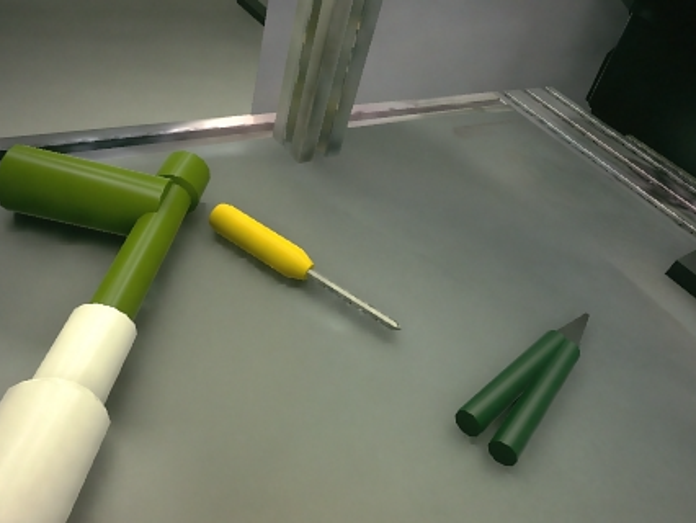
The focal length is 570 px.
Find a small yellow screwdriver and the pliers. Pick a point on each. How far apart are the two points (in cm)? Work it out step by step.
Small yellow screwdriver: pixel (283, 259), depth ≈ 24.5 cm
Pliers: pixel (559, 345), depth ≈ 24.9 cm
Offset in the image plane ≈ 12.6 cm
Depth offset = 24.9 − 24.5 = 0.4 cm
Distance = √(offset in the image plane² + depth offset²) = √(12.6² + 0.4²) = 12.6 cm
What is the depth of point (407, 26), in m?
0.378
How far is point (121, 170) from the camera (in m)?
0.236
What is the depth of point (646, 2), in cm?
44.1
